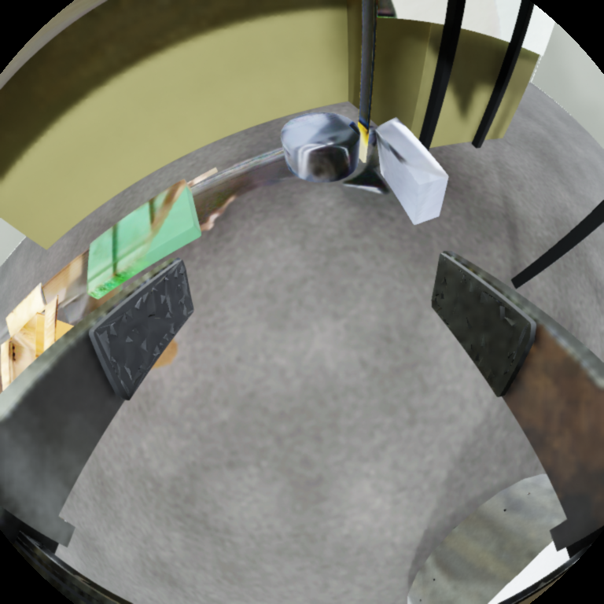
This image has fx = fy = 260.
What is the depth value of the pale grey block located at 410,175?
about 48.1 cm

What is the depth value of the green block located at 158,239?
about 41.3 cm

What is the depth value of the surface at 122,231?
about 43.8 cm

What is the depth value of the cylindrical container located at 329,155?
about 57.4 cm

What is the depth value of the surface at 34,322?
about 48.2 cm

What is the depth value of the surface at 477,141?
about 66.8 cm

